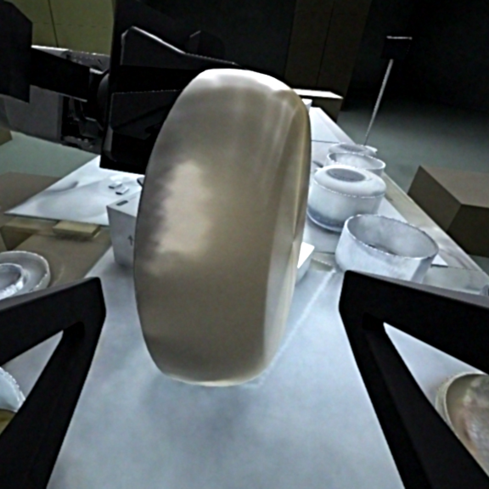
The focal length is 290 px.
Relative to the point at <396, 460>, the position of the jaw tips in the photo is higher.
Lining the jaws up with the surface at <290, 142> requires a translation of 2.2 cm right and 4.3 cm up.
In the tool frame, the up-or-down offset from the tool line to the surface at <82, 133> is 3.4 cm up.
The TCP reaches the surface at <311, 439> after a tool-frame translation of 8.6 cm right, 22.7 cm down and 10.1 cm forward.
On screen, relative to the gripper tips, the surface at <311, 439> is lower.
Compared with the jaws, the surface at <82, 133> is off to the left.
